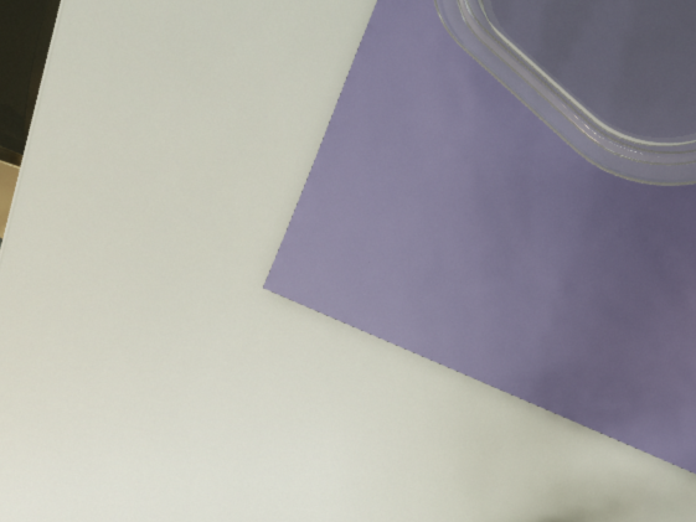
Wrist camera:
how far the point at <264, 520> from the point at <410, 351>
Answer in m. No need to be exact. 0.11 m
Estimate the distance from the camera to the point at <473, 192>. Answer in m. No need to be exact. 0.23 m
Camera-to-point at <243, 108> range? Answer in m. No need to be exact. 0.25 m
